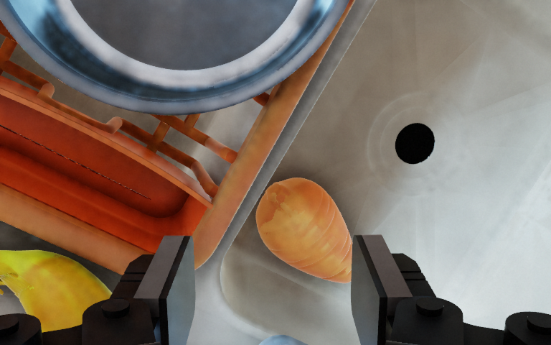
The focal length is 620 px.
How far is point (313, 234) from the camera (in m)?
0.241
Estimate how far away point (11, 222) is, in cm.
17.8
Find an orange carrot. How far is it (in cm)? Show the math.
Location: (310, 233)
Opposite edges: (292, 266), (328, 194)
Size in the image = sqrt((328 - 292)**2 + (266 - 194)**2) = 80 px
Actual size ~ 3.3 cm
Depth = focal length * actual size / size in the image = 620 * 3.3 / 80 = 25.6 cm
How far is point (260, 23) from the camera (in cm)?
18.4
